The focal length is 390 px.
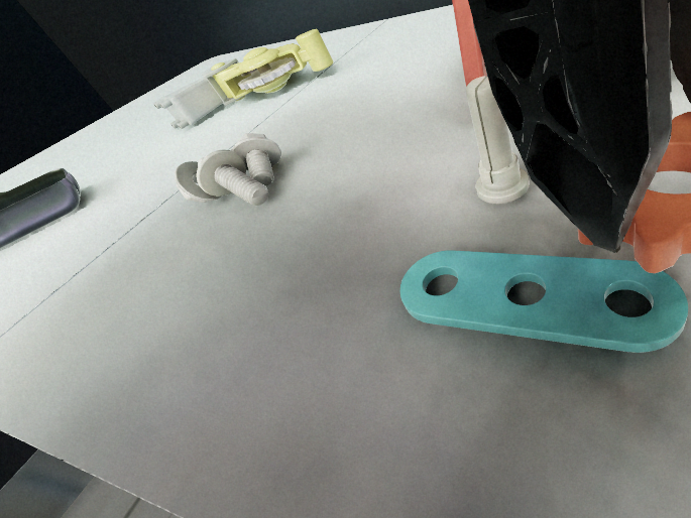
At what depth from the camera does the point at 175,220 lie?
1.034 ft

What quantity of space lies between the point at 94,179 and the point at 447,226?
40.3cm

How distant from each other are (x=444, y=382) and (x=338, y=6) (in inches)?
26.38

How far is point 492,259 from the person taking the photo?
149 millimetres

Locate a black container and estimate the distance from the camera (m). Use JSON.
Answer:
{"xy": [54, 201], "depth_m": 0.393}

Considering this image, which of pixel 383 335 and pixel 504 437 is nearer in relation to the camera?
pixel 504 437

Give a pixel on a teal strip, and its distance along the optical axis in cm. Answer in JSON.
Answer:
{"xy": [565, 281], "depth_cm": 12.6}

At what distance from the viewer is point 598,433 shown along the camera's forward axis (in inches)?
3.82

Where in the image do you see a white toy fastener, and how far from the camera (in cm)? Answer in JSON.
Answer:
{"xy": [494, 132], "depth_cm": 15.6}

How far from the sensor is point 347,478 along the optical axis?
127mm

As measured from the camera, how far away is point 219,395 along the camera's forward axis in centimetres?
17.6

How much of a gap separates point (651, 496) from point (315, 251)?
0.171m

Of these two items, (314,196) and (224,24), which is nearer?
(314,196)

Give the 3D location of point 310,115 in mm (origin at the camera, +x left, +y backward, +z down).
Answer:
(22, -374, -138)

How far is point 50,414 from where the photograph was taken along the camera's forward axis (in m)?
0.214

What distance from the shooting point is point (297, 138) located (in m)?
0.343

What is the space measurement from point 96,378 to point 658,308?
238mm

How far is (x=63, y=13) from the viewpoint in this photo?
0.969 metres

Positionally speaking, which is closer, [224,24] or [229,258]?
[229,258]

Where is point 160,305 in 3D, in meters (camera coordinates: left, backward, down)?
(0.087, -0.241, 0.022)
